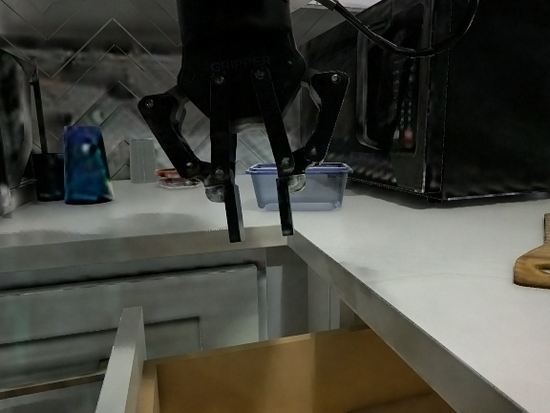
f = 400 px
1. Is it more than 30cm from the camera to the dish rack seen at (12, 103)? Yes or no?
Yes.
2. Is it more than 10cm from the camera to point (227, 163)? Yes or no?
Yes.
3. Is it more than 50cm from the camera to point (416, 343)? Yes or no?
No.
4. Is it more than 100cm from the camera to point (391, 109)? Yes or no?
No.
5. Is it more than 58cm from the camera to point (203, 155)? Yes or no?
Yes.
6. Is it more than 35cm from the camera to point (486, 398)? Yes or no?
No.
